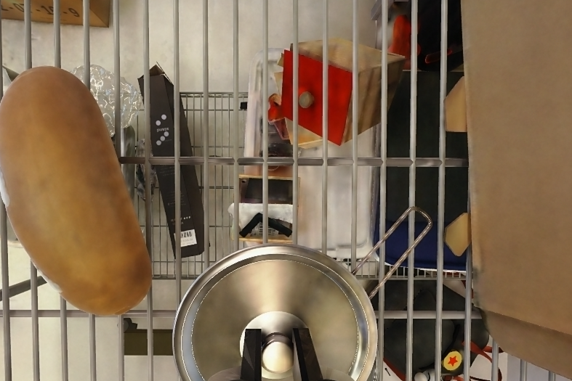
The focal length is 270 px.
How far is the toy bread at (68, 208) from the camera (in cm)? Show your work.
Physical size ≈ 12.6 cm
Edge pixels: (24, 71), (104, 315)
Size in pixels = √((104 − 24)² + (315 − 71)²) = 257 px
Distance = focal length × physical size / size in pixels = 270 × 12.6 / 257 = 13.2 cm
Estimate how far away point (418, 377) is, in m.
0.733
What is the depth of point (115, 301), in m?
0.140
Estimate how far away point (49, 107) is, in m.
0.125
